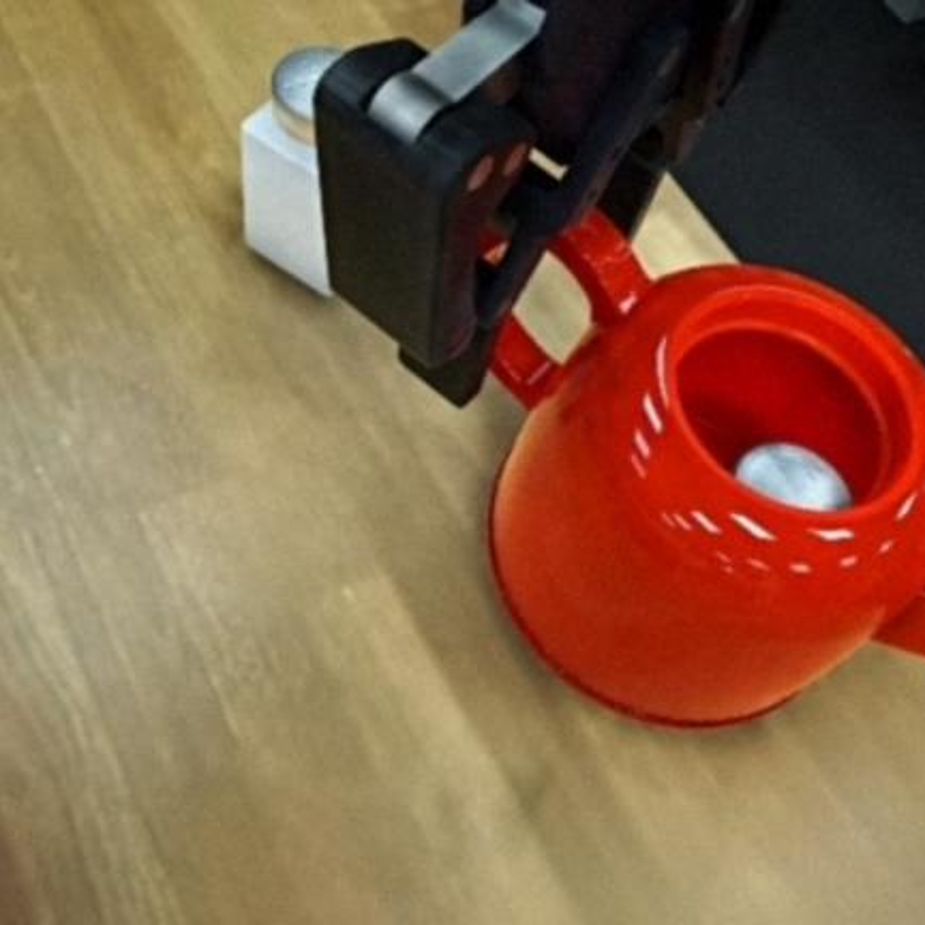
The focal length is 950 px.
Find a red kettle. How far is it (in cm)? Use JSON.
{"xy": [692, 562], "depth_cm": 19.9}
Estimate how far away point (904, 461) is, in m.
0.212
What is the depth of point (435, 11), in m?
0.388
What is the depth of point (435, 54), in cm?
14.4
